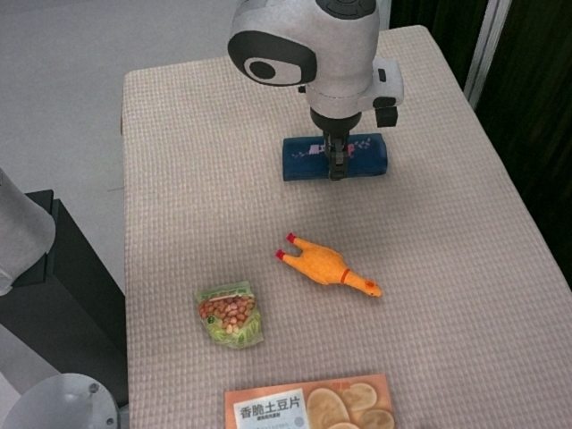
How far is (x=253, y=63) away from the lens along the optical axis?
64.2 cm

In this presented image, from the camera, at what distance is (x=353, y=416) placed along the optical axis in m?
0.641

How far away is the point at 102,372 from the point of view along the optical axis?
116.5cm

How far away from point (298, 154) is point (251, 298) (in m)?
0.268

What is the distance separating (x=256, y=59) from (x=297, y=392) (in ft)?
1.310

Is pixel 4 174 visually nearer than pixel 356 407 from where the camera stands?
No

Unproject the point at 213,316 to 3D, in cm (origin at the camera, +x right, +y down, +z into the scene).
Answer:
(-9.8, 13.8, 73.7)

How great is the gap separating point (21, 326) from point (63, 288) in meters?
0.154

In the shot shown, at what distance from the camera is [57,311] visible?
3.002 ft

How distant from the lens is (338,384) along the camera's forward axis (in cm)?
66.3

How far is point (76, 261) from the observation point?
0.926m

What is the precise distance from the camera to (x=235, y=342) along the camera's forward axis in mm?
733

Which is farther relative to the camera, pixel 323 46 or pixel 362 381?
pixel 362 381

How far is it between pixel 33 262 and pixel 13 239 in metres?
0.054

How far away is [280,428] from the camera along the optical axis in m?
0.638

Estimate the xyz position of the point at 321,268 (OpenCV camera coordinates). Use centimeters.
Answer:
(4.9, 7.5, 75.4)

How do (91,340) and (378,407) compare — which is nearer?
(378,407)
